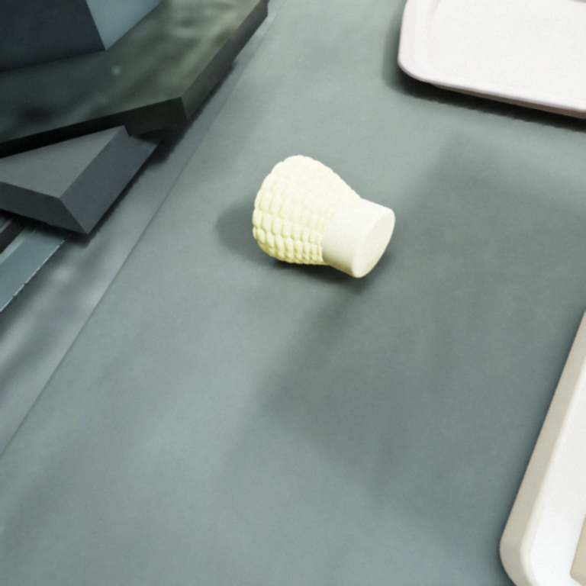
[INFO] measured distance the surface at column 247, row 474 to the surface at column 59, row 214: 3.8 inches
[INFO] the surface at column 110, row 72 to the surface at column 310, row 446 depth separation: 0.9 inches
[INFO] distance between the surface at column 100, row 91 and the surface at column 349, row 547: 6.2 inches
[INFO] the surface at column 310, row 446 to the surface at column 513, row 338 straight line: 3.1 inches
[INFO] farther of the surface at column 349, row 547 and the surface at column 513, row 338: The surface at column 513, row 338
[INFO] camera depth of the surface at column 100, row 91: 4.6 inches
[INFO] the surface at column 59, row 214 camera depth: 4.3 inches
[INFO] sensor-to-surface at column 247, row 474 distance: 3.8 inches
